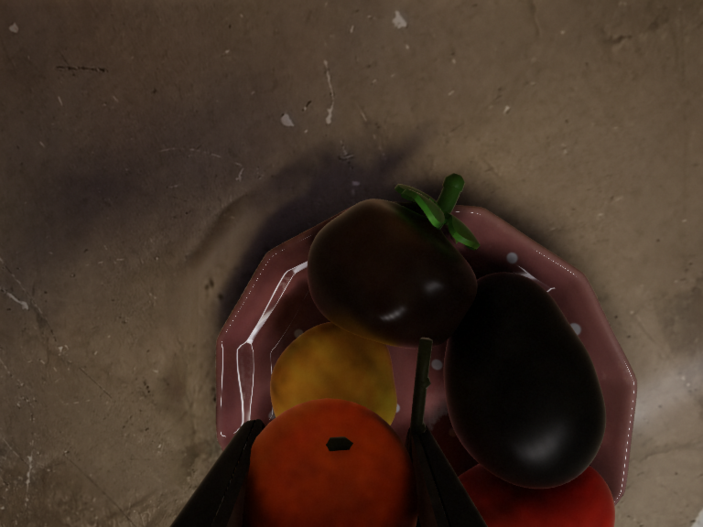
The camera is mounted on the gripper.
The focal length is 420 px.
- From the camera, how far is the spot at pixel (408,100) in centimeters?
- 20.3cm.
- Looking at this photo, is the spot at pixel (176,380) or the spot at pixel (512,315) farther from where the picture was taken?
- The spot at pixel (176,380).
- How far does the spot at pixel (612,450) lie from the point of view of this shot in centimeters?
- 18.3cm.
